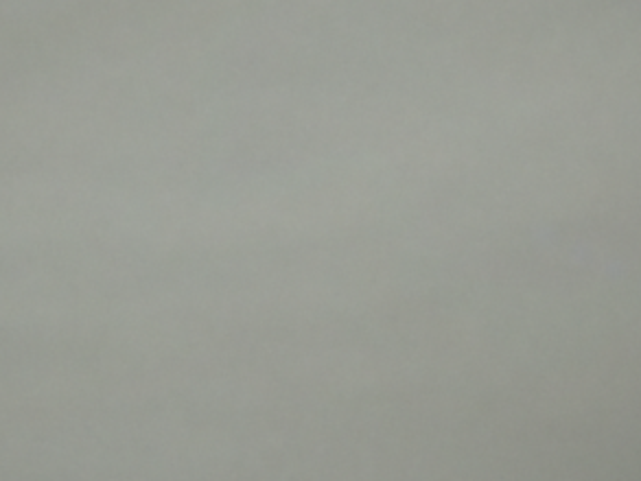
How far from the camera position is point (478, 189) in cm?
93.0

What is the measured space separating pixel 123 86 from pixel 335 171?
67mm

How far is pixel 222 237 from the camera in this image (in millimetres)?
896

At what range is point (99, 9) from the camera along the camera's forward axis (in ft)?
3.278

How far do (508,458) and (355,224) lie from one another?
0.351 ft

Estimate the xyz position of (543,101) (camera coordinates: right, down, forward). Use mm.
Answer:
(59, -37, 976)

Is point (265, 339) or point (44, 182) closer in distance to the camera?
point (265, 339)

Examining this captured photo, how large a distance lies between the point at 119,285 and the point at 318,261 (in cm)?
5.1

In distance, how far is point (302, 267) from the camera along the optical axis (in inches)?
34.90

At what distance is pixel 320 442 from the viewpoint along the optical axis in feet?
2.687

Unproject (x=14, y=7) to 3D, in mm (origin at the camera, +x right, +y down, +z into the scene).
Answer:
(-84, -64, 995)

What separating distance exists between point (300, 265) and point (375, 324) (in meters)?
0.031

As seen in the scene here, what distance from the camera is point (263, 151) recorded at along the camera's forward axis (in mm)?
936

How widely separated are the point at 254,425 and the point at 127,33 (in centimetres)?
19.5

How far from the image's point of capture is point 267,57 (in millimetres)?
983

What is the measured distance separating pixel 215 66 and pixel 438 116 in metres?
0.062

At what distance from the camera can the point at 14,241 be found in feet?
2.901

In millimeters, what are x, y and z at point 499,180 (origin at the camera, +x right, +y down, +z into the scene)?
(46, -15, 935)

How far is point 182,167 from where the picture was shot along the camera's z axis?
0.925 metres
